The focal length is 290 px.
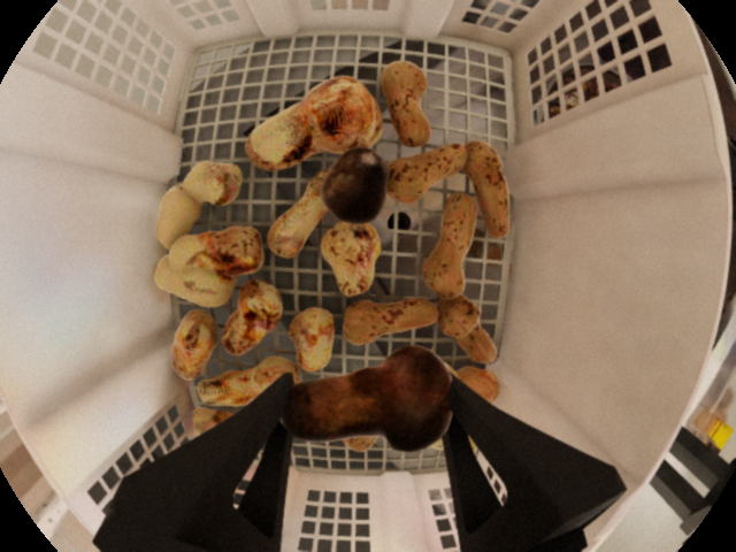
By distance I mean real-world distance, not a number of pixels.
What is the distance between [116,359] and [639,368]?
31.0 cm

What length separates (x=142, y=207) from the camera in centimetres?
16.0

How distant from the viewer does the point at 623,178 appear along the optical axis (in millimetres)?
97

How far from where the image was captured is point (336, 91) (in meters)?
0.136

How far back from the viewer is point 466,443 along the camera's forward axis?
85 mm

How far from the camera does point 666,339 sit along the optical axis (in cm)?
7.5

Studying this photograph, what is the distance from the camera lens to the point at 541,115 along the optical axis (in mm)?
417

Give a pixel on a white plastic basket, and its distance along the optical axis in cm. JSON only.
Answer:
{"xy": [575, 281], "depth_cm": 14.1}

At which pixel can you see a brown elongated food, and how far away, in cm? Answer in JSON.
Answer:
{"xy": [406, 420], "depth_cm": 8.0}

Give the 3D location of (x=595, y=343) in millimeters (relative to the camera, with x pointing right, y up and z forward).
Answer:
(127, -38, 122)

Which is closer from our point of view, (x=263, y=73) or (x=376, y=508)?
(x=263, y=73)

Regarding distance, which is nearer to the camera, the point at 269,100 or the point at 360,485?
the point at 269,100

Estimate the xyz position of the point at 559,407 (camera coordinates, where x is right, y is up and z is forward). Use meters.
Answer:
(0.123, -0.085, 0.142)

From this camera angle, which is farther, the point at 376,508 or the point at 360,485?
the point at 360,485

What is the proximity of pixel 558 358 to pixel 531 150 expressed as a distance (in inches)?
5.49

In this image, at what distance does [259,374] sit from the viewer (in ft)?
0.608

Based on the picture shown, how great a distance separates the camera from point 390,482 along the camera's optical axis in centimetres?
22.3

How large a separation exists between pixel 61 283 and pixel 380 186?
0.645 feet

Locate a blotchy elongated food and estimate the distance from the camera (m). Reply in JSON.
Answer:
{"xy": [204, 254], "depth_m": 0.158}

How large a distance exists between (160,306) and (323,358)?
141mm
